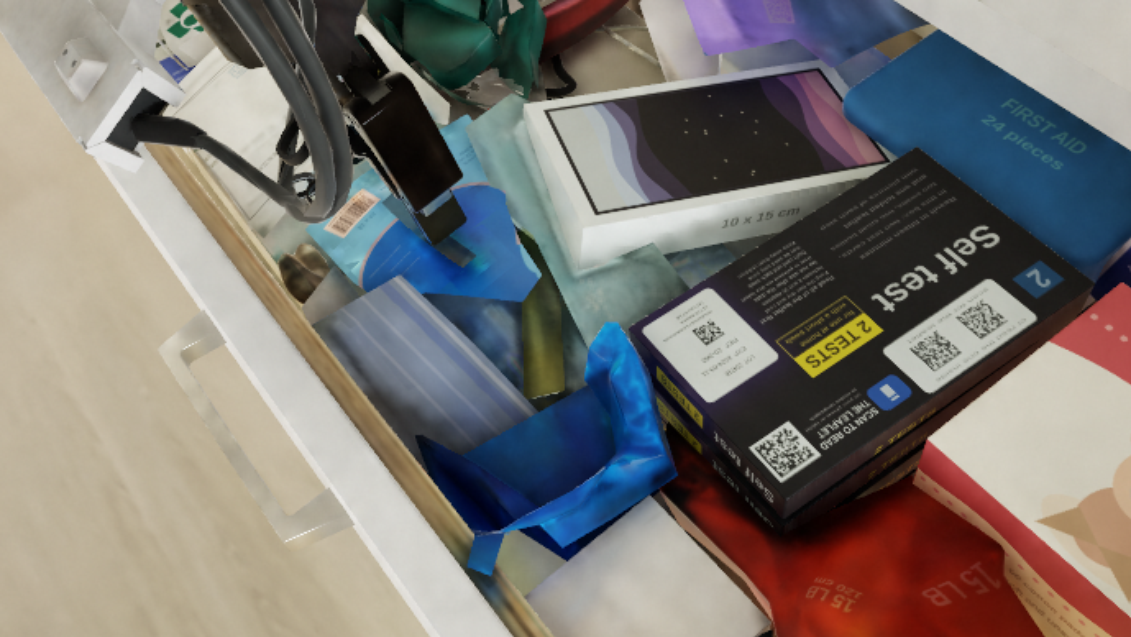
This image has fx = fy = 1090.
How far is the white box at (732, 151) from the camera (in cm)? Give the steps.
Physical span ≈ 16.9 cm
Endpoints: (548, 187), (858, 128)
Span in the image = sqrt((858 - 548)^2 + (187 - 128)^2) = 316 px
Depth = focal length * physical span / span in the image = 1090 * 16.9 / 316 = 58.3 cm
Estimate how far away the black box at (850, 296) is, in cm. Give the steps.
Physical span ≈ 11.2 cm
Endpoints: (797, 220), (932, 414)
Span in the image = sqrt((932 - 797)^2 + (414 - 220)^2) = 236 px
Depth = focal length * physical span / span in the image = 1090 * 11.2 / 236 = 51.7 cm
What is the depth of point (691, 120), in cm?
56.8
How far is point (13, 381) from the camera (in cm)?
152.6
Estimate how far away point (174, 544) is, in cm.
135.8
